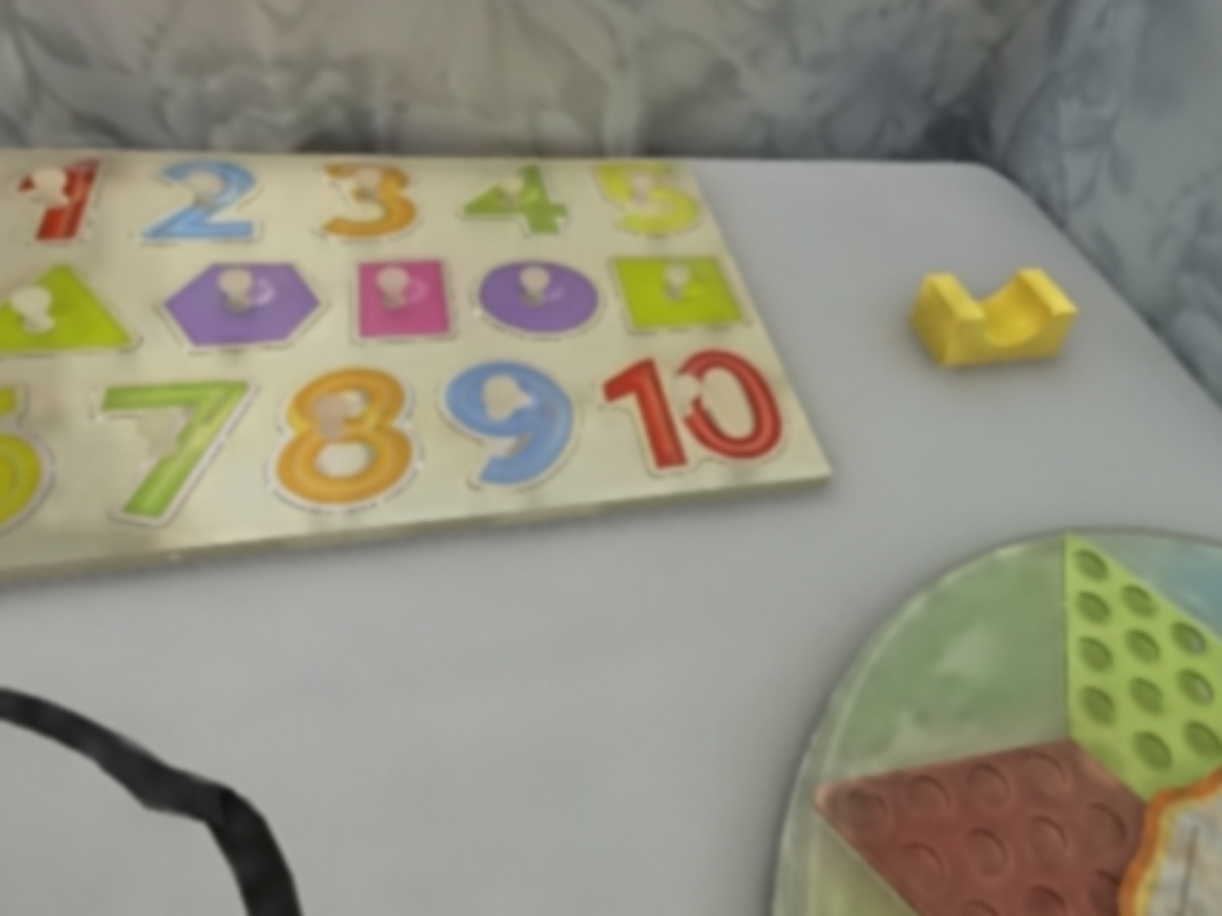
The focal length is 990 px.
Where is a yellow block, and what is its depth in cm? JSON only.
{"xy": [997, 330], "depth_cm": 43.6}
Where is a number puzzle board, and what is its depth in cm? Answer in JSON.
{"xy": [376, 281], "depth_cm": 36.4}
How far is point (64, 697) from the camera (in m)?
0.25
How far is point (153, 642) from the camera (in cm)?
26.3
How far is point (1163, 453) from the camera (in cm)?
40.7
